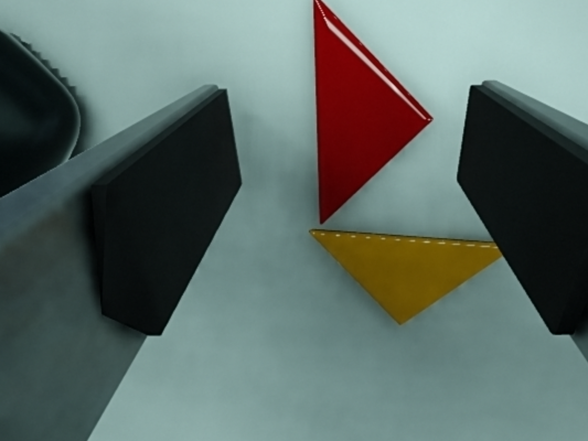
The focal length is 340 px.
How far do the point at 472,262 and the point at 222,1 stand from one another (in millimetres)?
134

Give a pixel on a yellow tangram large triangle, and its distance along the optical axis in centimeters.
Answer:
(389, 271), 13.9 centimeters

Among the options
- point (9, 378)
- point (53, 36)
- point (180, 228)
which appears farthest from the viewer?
point (53, 36)

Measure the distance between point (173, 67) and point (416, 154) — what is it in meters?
0.093

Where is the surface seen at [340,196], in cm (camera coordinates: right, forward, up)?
(2.0, 12.8, 1.1)

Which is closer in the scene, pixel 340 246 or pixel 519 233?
pixel 519 233

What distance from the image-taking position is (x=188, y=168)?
0.069m

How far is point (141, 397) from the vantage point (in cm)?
19.2

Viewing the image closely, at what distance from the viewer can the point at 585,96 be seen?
101 millimetres

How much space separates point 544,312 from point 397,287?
89 millimetres

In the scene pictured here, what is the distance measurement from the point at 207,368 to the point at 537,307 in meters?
0.154

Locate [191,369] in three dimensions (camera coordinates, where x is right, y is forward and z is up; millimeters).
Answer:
(-42, 181, -63)

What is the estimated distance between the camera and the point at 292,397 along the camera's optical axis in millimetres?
181

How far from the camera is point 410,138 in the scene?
0.115 metres

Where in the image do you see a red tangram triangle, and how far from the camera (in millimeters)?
(363, 128), 115 millimeters

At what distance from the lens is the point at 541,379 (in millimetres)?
158

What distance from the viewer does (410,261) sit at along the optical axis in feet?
0.447

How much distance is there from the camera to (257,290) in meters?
0.157
